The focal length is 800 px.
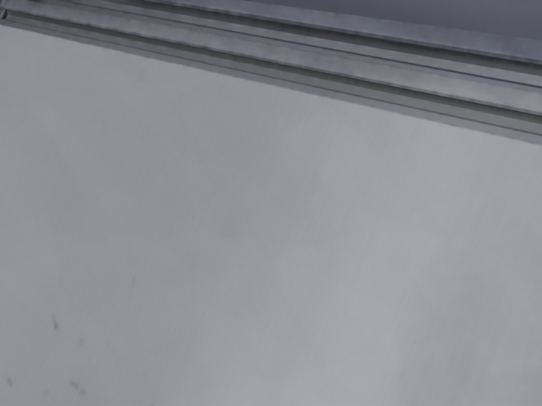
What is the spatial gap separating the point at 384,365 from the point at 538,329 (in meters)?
0.066

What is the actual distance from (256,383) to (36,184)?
223 millimetres

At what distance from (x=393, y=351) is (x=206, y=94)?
189 millimetres

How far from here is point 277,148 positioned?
40.4 centimetres

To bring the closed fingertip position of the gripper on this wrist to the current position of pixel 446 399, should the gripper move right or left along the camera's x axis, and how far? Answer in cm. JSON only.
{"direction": "right", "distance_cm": 7.2}

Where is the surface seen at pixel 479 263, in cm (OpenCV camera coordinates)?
(8.4, 2.4, 32.1)

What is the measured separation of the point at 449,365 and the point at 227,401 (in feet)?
0.364

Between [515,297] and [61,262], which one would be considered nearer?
[515,297]

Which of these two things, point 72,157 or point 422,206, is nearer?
point 422,206

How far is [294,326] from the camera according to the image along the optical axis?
14.31 inches

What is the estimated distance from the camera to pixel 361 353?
339 mm

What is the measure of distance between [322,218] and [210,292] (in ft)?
0.231

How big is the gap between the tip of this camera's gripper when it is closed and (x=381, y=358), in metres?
0.232

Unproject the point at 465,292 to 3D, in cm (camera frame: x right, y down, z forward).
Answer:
(7.9, 3.6, 32.0)

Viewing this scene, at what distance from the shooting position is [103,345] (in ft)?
1.415

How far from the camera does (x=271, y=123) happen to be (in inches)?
16.21

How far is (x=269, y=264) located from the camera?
38.3 centimetres

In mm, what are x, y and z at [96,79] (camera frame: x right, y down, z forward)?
(-110, -78, 511)

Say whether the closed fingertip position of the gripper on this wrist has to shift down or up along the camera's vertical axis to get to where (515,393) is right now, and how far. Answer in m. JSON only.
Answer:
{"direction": "down", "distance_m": 0.048}

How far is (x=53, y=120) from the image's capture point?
52.3cm

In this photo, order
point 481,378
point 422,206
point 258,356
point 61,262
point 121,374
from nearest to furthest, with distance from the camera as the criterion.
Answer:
point 481,378 → point 422,206 → point 258,356 → point 121,374 → point 61,262

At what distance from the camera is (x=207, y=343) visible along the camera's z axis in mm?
390

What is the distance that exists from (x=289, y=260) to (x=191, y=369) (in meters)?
0.073

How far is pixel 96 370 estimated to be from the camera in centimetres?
42.8

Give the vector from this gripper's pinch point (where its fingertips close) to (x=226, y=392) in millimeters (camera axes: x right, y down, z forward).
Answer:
(-18, 65, 264)

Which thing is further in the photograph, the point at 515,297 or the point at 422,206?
the point at 422,206

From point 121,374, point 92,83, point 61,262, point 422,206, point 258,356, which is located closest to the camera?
point 422,206
